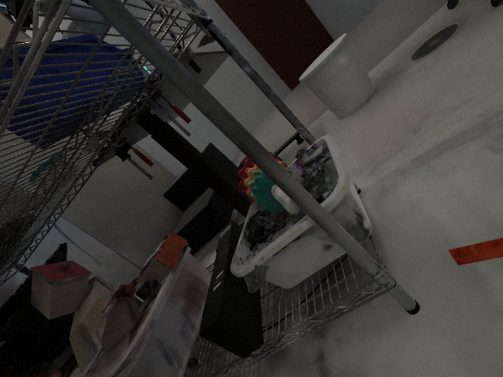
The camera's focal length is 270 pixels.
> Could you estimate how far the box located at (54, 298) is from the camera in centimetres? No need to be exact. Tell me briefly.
Depth: 67 centimeters.
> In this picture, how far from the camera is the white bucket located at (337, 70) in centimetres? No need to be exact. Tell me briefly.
About 144 centimeters from the camera.
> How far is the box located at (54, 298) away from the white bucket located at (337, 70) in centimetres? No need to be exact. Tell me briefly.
About 148 centimeters.
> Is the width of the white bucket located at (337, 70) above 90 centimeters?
No.
